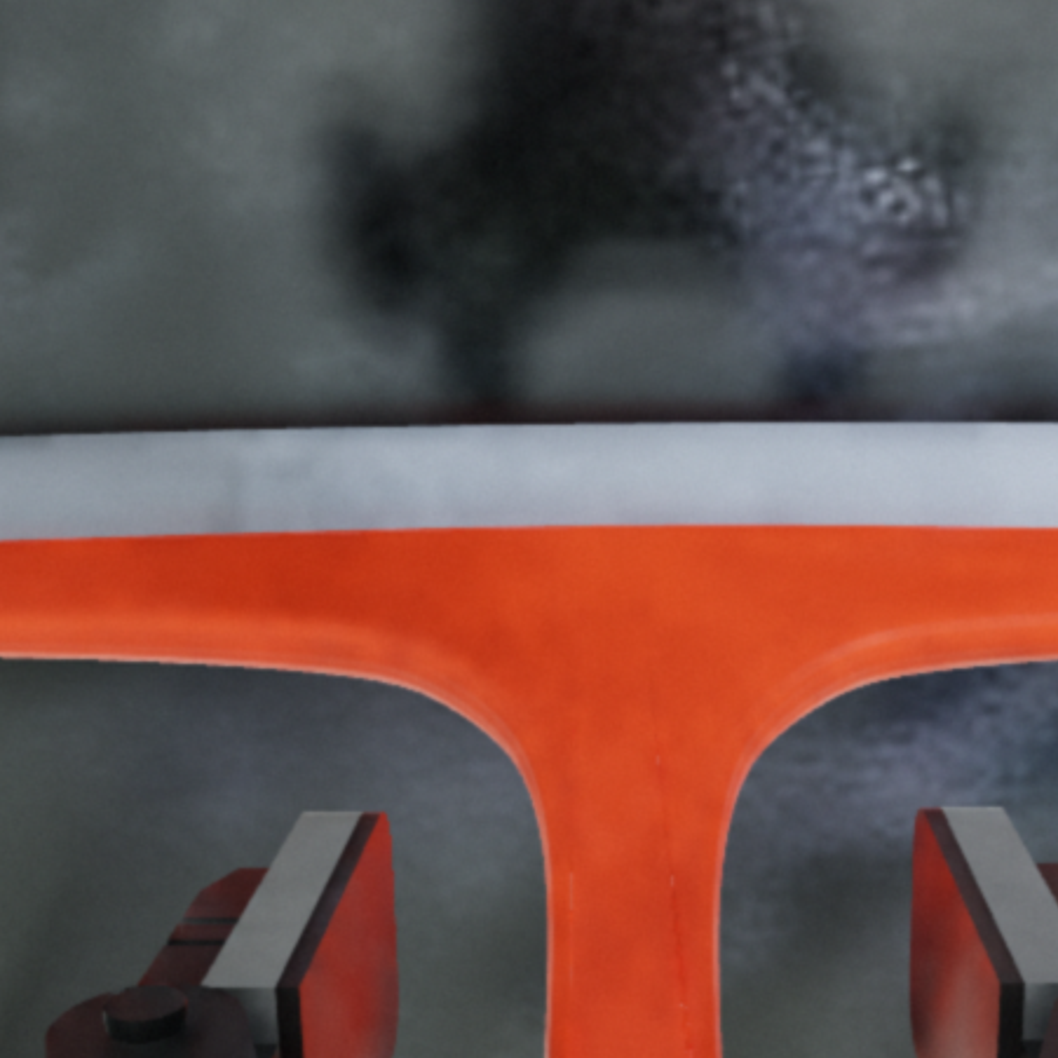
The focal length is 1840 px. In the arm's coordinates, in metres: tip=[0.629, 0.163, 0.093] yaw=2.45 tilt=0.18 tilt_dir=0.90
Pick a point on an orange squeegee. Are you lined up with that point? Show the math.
Orange squeegee: pixel (655, 538)
Where the gripper would land: (651, 779)
Gap right in the picture ≈ 0.000 m
Gap up in the picture ≈ 0.012 m
Picture right, in the arm's axes = (cos(yaw), sin(yaw)) = (cos(2.45), sin(2.45)) = (-0.770, 0.638)
Picture up, in the arm's axes = (-sin(yaw), cos(yaw)) = (-0.638, -0.770)
Move = gap right × picture right + gap up × picture up = 0.000 × (-0.770, 0.638) + 0.012 × (-0.638, -0.770) = (-0.008, -0.009) m
Target = tip + move = (0.629, 0.163) + (-0.008, -0.009) = (0.621, 0.154) m
Distance to move = √((-0.008)² + (-0.009)²) = 0.012 m
Lined up (within 0.02 m)? 0.012 < 0.02, so yes
